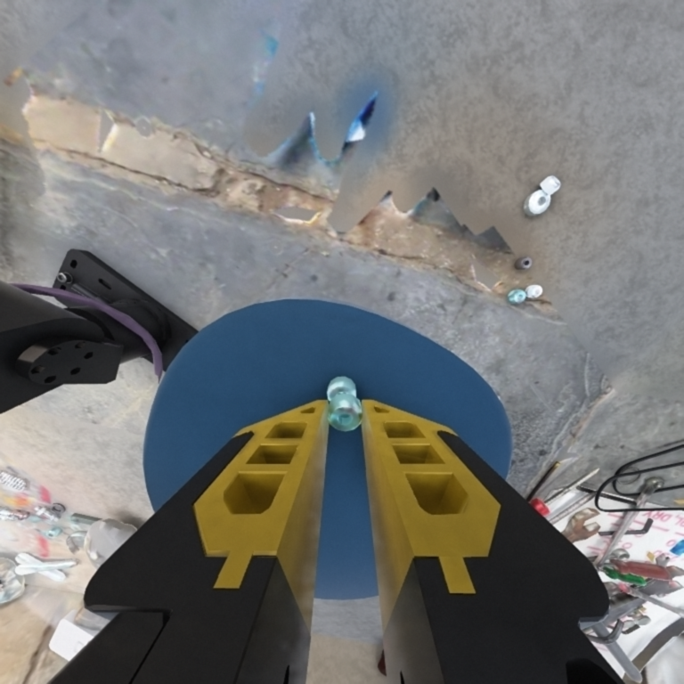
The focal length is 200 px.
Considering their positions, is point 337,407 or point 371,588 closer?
point 337,407

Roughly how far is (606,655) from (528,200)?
991 millimetres

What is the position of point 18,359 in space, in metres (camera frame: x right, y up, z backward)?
(-0.200, -0.011, -0.124)

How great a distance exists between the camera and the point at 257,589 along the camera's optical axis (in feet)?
0.09

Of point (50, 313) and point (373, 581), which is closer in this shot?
point (50, 313)

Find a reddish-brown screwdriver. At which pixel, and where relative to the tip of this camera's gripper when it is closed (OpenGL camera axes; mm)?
(640, 570), offset (542, -384, -270)

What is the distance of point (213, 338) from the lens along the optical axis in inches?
4.21

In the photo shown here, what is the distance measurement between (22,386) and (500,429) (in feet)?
1.01

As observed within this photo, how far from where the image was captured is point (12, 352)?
12.0cm

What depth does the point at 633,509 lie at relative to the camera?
1.081 ft

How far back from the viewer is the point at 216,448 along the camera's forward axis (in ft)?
0.41

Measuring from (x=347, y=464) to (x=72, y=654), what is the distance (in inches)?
25.91

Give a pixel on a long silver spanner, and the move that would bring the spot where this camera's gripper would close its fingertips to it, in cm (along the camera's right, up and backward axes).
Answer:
[621, 530], offset (47.9, -29.3, -25.0)

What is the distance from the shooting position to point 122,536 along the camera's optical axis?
0.32 m

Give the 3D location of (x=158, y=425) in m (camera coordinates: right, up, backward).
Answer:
(-0.112, -0.051, -0.122)

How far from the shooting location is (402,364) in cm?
10.9

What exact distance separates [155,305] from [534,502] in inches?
23.79

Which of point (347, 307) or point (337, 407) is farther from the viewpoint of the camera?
point (347, 307)

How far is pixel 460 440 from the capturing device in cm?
5.8
